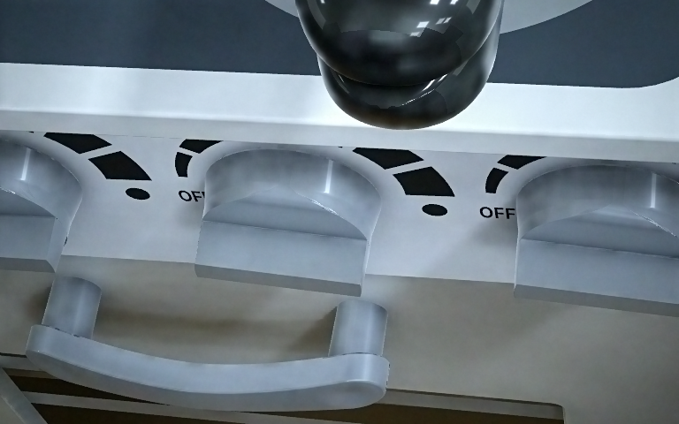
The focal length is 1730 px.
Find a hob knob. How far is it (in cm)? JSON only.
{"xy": [253, 208], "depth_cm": 37.7}
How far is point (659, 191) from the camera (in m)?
0.362
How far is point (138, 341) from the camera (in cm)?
50.0
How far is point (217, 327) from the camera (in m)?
0.481
